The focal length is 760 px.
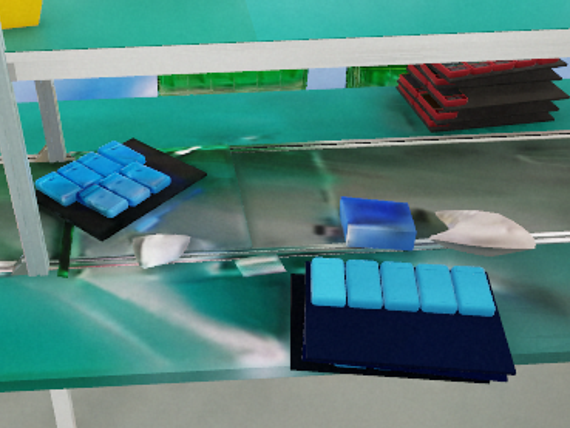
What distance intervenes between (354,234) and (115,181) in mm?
573

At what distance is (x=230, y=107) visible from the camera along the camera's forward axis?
2.184 m

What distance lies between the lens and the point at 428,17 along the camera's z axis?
4.784 ft

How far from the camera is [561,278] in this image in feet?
5.395

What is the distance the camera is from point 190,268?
62.87 inches

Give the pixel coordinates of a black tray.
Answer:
[93, 221]

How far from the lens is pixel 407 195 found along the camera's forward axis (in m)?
1.863

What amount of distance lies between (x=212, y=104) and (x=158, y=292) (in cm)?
82.0

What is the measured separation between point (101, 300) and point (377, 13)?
2.516 ft

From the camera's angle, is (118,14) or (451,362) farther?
(118,14)

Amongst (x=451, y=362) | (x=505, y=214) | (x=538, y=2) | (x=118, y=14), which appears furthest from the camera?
(x=505, y=214)

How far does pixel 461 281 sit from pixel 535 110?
856 millimetres

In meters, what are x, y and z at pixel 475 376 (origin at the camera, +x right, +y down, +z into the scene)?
(0.323, 0.280, 1.359)

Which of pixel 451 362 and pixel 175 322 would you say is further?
pixel 175 322

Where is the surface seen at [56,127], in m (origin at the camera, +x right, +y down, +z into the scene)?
(-0.565, -0.216, 1.842)

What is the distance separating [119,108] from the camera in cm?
214.9

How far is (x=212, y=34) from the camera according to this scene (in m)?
1.366

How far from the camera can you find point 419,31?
1.405 m
